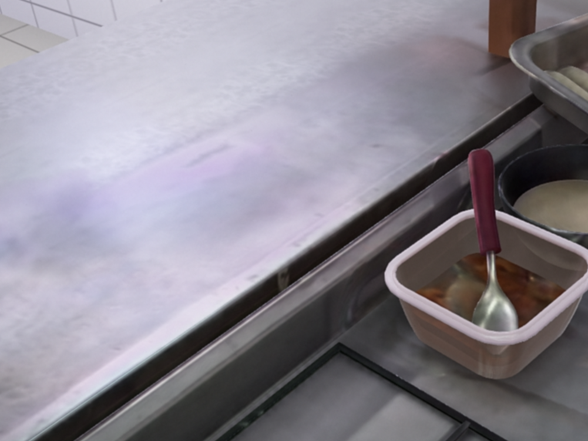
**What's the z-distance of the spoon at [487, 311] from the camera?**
53.5 cm

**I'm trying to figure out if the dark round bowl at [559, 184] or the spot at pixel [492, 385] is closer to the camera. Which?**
The spot at pixel [492, 385]

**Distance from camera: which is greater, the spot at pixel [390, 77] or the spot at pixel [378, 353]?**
The spot at pixel [390, 77]

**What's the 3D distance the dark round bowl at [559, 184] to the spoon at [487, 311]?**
16.1 cm

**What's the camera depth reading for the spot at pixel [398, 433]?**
49.8 cm

